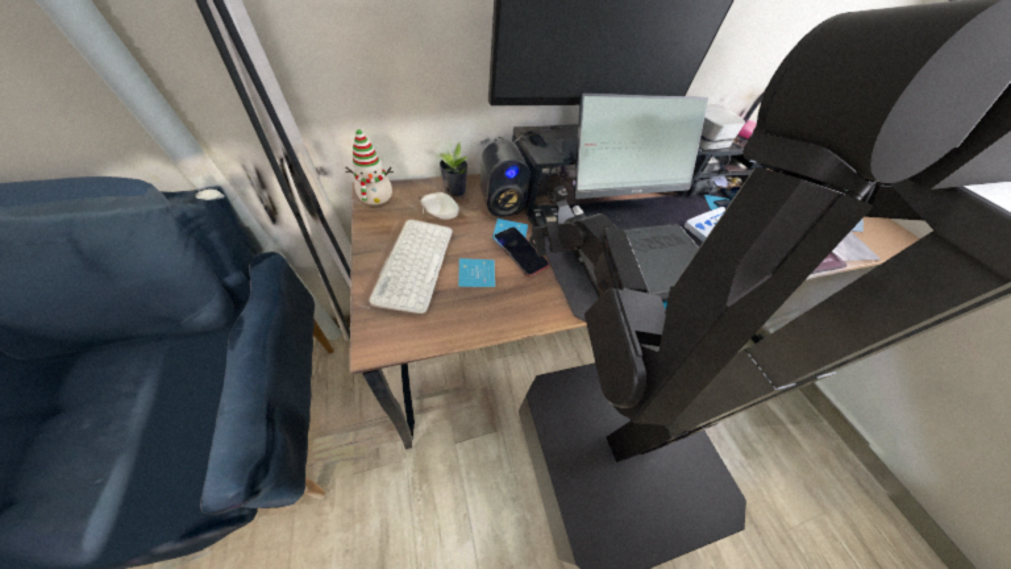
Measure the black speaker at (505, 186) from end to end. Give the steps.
Actual size: about 20.8 cm
Edge pixels: (505, 139), (505, 217)
Size in pixels = 217 - 139 = 78 px
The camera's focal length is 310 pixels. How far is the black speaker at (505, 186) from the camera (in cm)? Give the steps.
Distance = focal length * actual size / size in pixels = 310 * 20.8 / 78 = 82.7 cm
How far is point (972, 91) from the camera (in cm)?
23.2
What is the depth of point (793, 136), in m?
0.288
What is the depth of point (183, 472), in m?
0.727
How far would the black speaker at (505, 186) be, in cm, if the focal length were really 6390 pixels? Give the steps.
Distance = focal length * actual size / size in pixels = 6390 * 20.8 / 78 = 1704.0 cm
